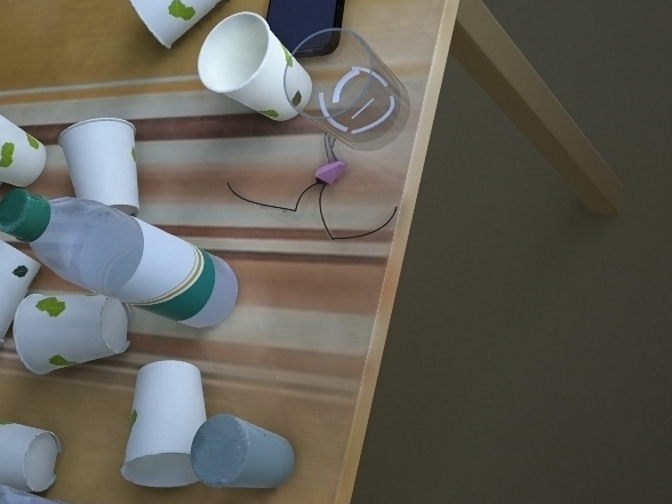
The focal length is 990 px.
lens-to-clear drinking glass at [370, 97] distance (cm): 74.0
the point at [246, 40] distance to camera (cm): 84.4
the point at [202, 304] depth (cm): 79.3
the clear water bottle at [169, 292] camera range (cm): 75.8
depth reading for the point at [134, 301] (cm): 74.9
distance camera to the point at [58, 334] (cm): 84.8
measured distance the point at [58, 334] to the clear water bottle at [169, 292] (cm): 14.8
